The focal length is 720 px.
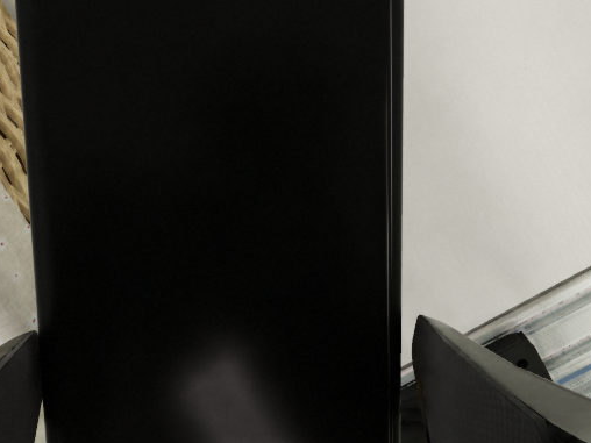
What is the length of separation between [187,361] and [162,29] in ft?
0.21

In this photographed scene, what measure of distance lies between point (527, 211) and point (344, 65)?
0.966 ft

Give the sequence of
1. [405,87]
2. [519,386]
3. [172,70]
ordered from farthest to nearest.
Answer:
[405,87]
[172,70]
[519,386]

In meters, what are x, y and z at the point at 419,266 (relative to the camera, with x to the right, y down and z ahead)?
(0.070, 0.026, 0.410)

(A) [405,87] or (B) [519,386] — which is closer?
(B) [519,386]

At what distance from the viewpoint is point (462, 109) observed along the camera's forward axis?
37.9 cm

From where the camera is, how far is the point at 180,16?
0.435 ft

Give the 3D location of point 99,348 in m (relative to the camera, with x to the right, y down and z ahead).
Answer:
(-0.039, 0.025, 0.141)

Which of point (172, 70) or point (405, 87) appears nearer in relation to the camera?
point (172, 70)

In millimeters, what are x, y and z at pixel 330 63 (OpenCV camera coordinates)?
(7, -30, 135)

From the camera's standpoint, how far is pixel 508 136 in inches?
15.25

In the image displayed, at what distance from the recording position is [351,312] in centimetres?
14.3

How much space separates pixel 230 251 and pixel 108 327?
1.13 inches

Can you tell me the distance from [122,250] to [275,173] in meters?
0.03

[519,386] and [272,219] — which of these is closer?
[519,386]

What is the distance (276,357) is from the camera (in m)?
0.14

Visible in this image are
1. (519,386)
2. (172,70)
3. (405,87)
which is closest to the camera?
(519,386)

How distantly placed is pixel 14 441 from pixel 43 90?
0.07 metres

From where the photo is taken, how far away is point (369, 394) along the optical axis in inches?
5.72

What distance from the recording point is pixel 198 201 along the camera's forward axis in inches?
5.43

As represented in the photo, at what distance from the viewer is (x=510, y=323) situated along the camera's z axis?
0.43 meters

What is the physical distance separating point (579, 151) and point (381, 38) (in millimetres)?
293

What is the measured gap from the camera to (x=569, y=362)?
44.1 cm
